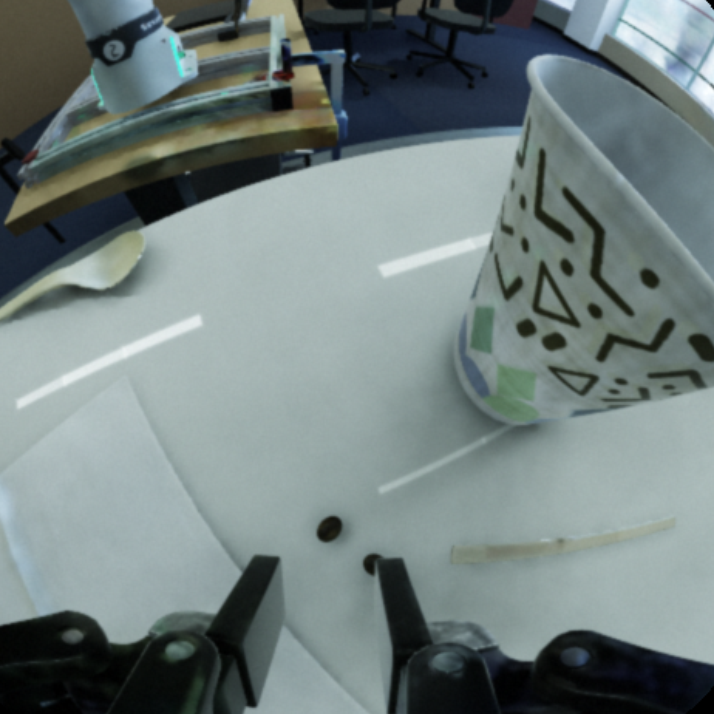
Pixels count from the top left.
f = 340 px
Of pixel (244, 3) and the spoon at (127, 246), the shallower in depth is the spoon at (127, 246).
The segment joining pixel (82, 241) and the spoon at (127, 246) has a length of 1673 mm.
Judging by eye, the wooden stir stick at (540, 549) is 112 mm from the camera.
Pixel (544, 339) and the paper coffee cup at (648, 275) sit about 34 mm from each other.
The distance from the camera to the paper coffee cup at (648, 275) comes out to 36 mm.
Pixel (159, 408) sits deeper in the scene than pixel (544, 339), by 60 mm.
